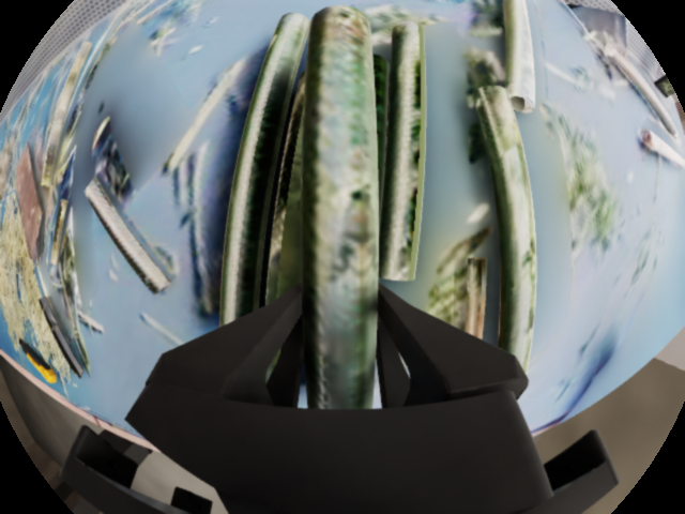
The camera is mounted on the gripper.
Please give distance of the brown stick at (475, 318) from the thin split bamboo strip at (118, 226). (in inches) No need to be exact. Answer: 11 inches
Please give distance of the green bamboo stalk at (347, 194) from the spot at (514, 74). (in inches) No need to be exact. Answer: 7 inches
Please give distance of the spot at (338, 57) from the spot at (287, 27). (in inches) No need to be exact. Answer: 4 inches
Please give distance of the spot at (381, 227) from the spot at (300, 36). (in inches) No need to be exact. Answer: 6 inches
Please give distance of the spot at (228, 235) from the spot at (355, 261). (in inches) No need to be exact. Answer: 4 inches
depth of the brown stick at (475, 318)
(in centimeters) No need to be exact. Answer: 16 centimeters
